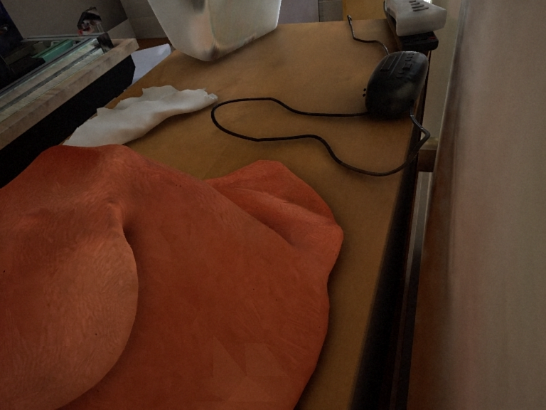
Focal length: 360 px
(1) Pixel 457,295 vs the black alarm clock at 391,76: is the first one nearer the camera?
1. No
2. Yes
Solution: 2. Yes
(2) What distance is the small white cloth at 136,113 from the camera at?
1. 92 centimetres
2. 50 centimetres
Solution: 2. 50 centimetres
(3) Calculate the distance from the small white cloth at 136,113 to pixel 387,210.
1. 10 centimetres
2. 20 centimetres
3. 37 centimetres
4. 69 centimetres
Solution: 3. 37 centimetres
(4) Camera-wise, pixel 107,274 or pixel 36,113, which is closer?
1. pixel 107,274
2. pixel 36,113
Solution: 1. pixel 107,274
